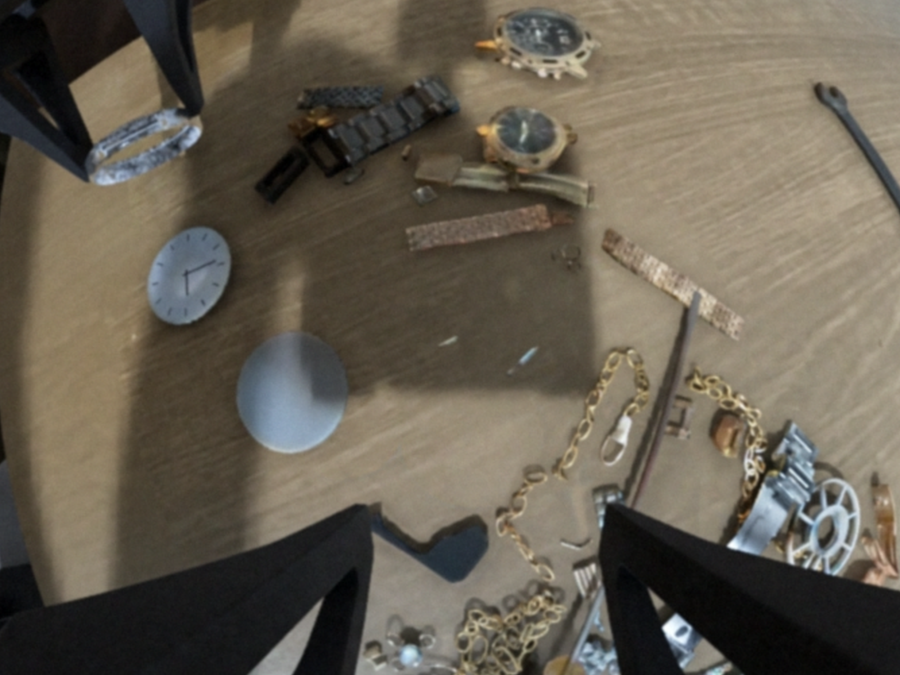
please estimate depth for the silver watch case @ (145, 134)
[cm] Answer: about 11.6 centimeters
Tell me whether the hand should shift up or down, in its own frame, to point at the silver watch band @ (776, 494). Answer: down
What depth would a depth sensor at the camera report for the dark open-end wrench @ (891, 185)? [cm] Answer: about 18.5 centimeters
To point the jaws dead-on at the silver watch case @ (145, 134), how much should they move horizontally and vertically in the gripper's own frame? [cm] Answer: left: 11.1 centimeters and up: 10.2 centimeters
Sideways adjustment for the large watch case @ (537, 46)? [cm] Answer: right: 2.6 centimeters
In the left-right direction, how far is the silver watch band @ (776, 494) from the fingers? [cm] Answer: right: 11.3 centimeters
